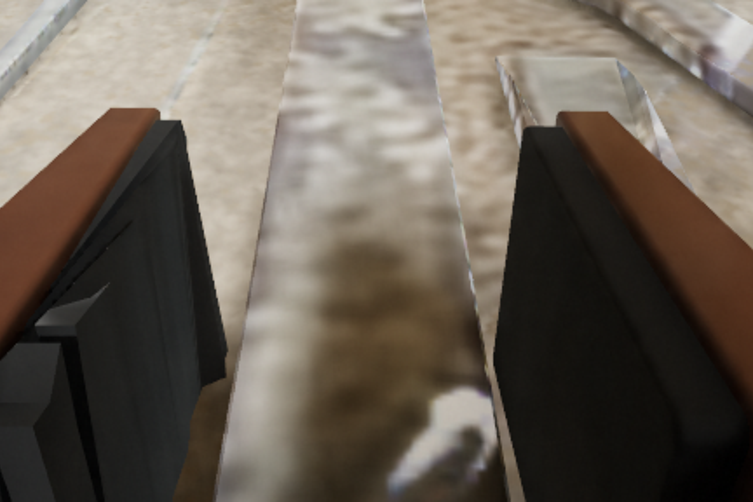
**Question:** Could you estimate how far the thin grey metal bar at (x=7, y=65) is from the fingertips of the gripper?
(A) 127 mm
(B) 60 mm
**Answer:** A

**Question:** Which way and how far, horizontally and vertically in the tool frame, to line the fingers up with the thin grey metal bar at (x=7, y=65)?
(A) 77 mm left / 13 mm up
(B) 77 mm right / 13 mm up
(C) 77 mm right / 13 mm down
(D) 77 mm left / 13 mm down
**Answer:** D

